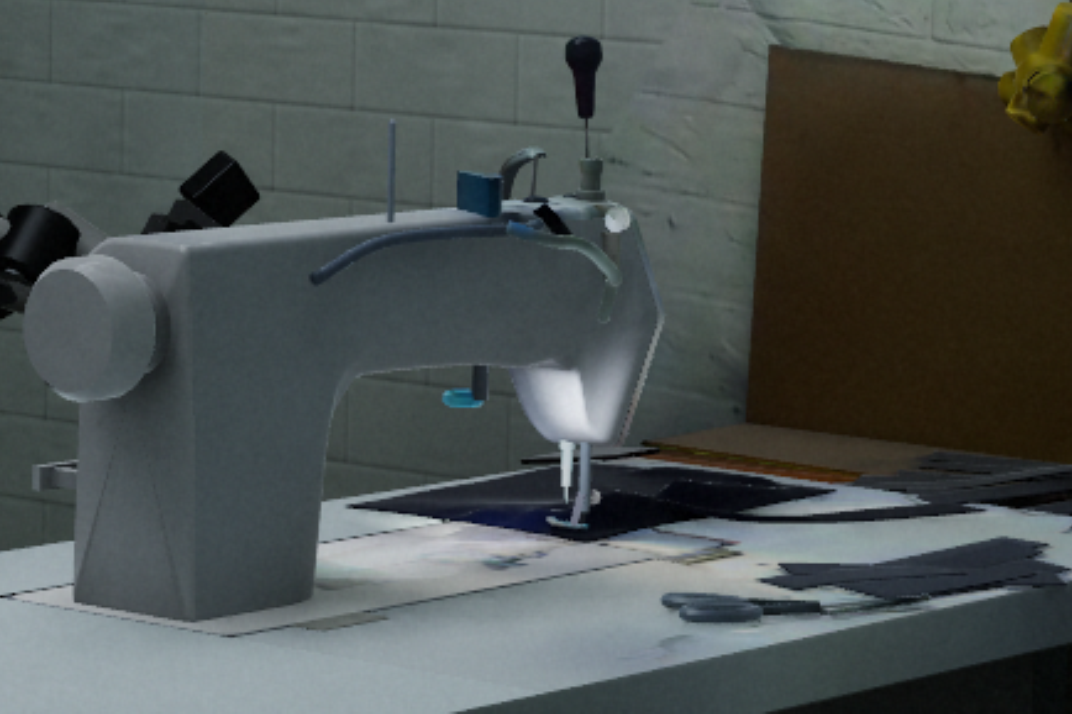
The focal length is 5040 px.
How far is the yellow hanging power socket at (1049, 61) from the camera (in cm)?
363.8
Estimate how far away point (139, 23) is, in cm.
420.7
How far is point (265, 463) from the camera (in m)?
2.921
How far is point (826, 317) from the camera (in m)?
3.777
